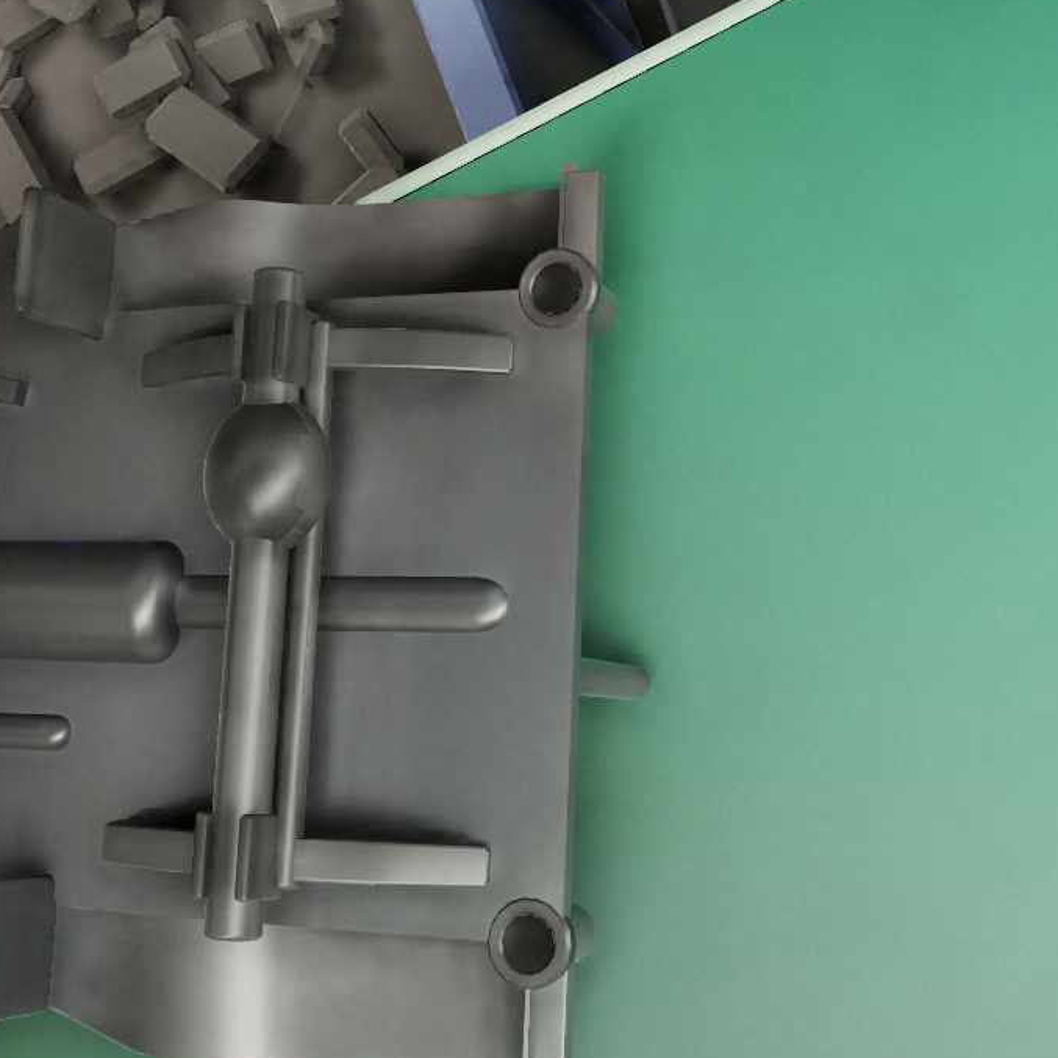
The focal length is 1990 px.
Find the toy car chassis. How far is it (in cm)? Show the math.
Pixel: (3, 635)
Endpoints: (128, 223), (128, 1049)
Apparent size = 1049 - 223 = 826 px
Actual size ~ 7.2 cm
Depth = focal length * actual size / apparent size = 1990 * 7.2 / 826 = 17.3 cm
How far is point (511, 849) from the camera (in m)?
0.153
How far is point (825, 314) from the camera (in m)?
0.177
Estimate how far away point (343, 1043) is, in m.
0.175
